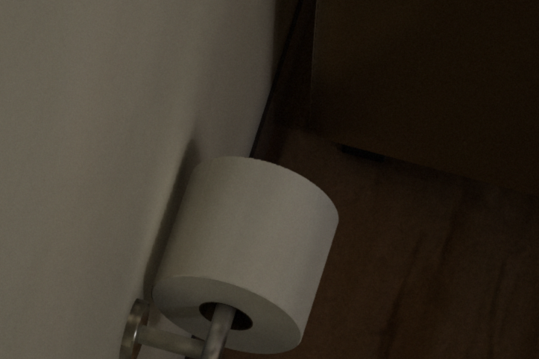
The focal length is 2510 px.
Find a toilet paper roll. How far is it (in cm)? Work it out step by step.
Pixel: (234, 228)
Opposite edges: (172, 229), (320, 279)
Apparent span = sqrt((320 - 172)^2 + (279 - 229)^2) = 156 px
Physical span: about 11.6 cm
Depth = focal length * physical span / apparent span = 2510 * 11.6 / 156 = 186.6 cm
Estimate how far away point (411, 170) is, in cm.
244.9
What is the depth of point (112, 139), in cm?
156.4
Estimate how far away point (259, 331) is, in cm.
186.9
